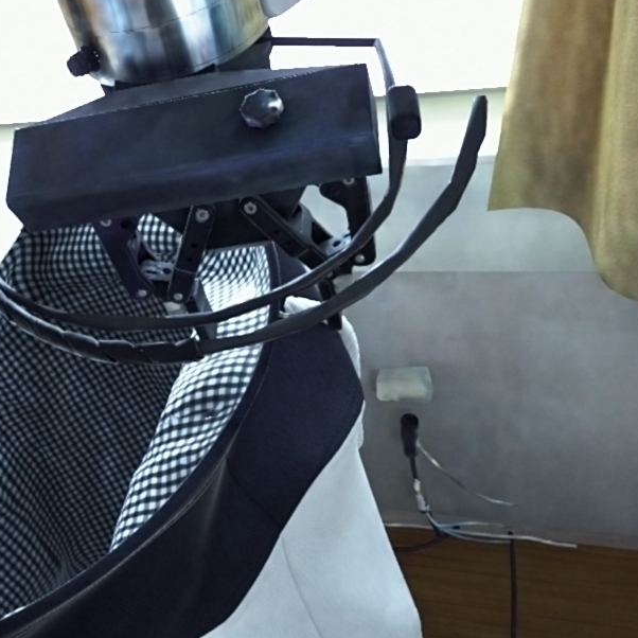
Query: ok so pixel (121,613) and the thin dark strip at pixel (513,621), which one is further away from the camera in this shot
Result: The thin dark strip at pixel (513,621) sits farther back.
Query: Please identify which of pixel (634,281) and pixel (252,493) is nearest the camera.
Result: It looks like pixel (252,493) is nearer.
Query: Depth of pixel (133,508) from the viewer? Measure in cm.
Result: About 45.9 cm from the camera.
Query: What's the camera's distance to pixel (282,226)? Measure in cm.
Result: Maybe 43.1 cm.
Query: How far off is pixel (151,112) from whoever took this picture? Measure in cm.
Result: About 33.0 cm.
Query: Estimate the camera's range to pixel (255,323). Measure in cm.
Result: Approximately 50.2 cm.
